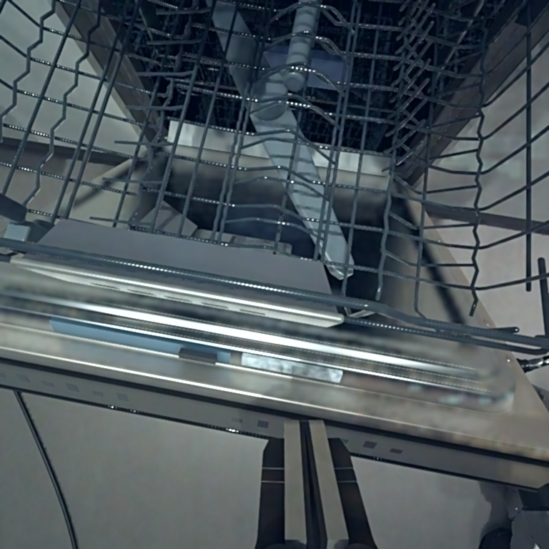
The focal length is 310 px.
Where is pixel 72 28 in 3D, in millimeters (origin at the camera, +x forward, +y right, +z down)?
(441, -291, -354)

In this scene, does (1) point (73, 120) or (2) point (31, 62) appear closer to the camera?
(2) point (31, 62)

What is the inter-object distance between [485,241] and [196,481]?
92.9 centimetres

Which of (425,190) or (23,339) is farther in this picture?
(425,190)

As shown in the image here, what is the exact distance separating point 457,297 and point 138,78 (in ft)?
2.067

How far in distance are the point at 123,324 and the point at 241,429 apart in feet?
0.439

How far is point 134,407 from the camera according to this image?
264 mm

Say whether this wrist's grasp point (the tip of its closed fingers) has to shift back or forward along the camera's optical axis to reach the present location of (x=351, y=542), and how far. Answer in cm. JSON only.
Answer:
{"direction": "back", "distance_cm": 2.9}

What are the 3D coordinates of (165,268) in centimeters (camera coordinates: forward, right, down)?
(13.5, -4.8, -0.3)

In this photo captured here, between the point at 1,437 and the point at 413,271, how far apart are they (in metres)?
0.957

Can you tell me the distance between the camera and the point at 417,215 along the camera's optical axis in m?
0.481

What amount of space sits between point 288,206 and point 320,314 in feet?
1.066

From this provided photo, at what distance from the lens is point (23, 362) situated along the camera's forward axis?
0.815ft

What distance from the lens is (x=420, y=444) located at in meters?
0.237

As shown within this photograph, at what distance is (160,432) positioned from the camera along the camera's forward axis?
714 mm

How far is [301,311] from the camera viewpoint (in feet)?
0.529

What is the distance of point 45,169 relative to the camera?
859mm

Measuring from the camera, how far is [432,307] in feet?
1.012

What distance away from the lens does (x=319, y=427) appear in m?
0.102

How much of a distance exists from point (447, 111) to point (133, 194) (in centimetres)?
51.2

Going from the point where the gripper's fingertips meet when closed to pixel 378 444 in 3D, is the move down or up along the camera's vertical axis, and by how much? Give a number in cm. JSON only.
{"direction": "down", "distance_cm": 7.4}

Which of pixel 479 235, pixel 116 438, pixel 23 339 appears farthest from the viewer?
pixel 479 235

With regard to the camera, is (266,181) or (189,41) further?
(266,181)

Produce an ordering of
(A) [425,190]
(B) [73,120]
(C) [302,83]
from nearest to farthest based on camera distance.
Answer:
(A) [425,190] < (C) [302,83] < (B) [73,120]

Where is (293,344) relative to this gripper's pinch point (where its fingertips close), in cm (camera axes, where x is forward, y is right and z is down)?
(14.5, 0.5, -0.4)

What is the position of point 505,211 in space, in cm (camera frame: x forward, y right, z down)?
(69.2, 52.4, -14.2)

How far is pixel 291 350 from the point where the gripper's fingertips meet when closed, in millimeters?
143
